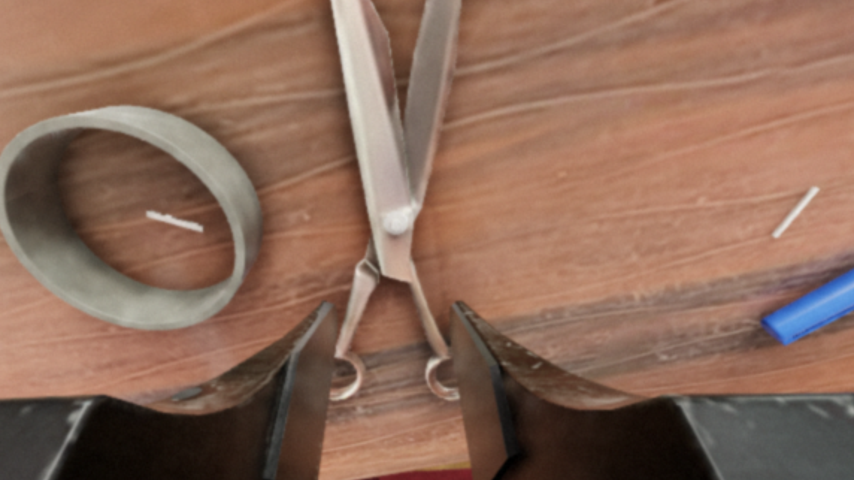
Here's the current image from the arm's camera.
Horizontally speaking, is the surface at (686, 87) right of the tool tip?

yes

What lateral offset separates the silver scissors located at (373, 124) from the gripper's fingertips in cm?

0.4 centimeters left

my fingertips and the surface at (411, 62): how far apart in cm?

8.1 centimeters

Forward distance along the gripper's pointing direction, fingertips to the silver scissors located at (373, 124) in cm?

2.3 centimeters

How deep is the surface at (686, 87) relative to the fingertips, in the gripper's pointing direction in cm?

3.3 centimeters

